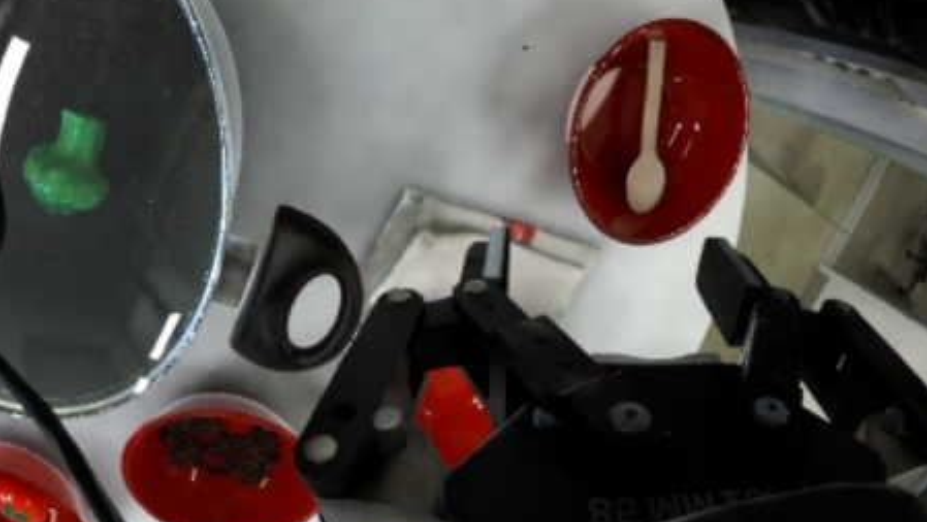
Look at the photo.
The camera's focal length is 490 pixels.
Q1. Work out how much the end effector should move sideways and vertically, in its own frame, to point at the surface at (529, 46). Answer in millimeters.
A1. Left: 26 millimeters, then up: 57 millimeters

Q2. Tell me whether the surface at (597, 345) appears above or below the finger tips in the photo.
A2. Below

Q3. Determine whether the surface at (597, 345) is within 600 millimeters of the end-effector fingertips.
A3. Yes

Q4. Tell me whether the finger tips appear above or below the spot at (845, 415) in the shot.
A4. Above

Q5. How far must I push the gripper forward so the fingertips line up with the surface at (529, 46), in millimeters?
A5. 179 millimeters

